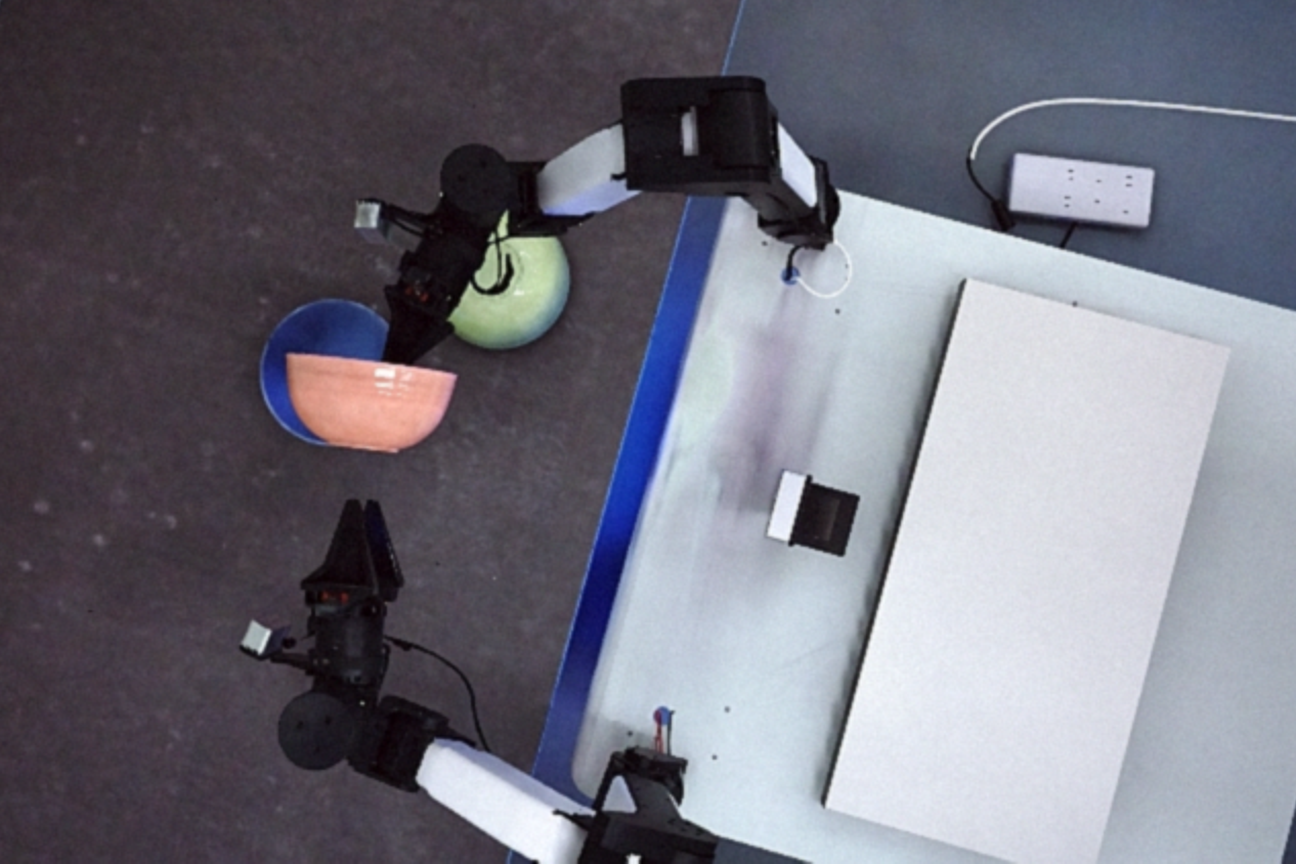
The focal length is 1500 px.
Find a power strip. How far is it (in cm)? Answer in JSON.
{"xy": [1069, 185], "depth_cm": 229.5}
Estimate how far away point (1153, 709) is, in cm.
152.7
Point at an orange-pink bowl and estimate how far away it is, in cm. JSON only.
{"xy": [408, 408], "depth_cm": 125.1}
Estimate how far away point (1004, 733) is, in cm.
150.1
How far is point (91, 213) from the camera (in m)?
1.60
